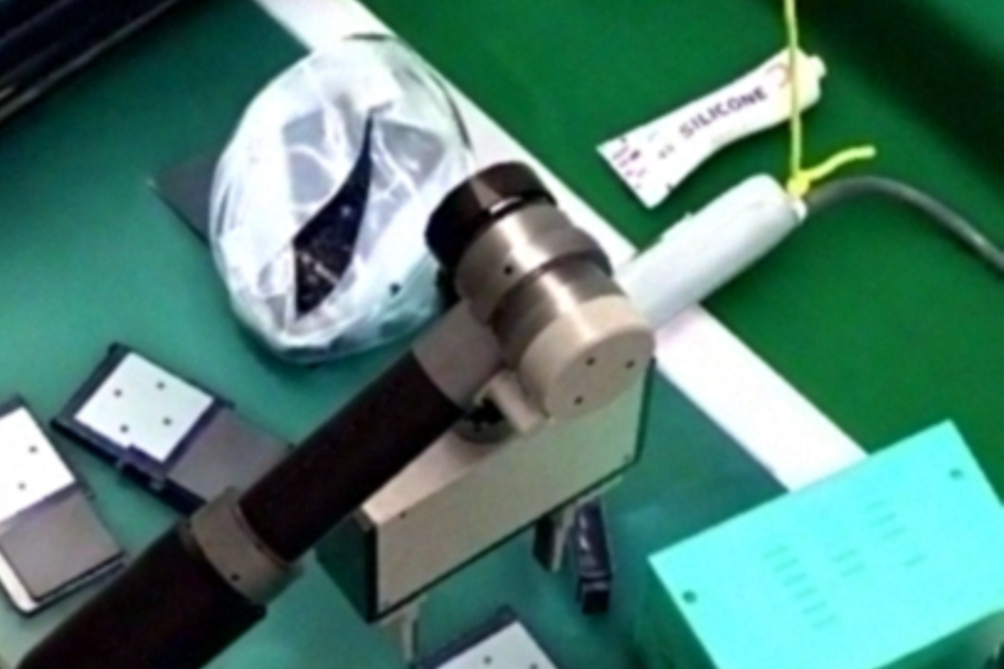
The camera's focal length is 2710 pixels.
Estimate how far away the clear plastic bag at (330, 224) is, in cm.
145.4
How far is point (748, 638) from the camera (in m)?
1.254
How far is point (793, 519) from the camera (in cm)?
128.2
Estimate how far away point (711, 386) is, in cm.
143.6
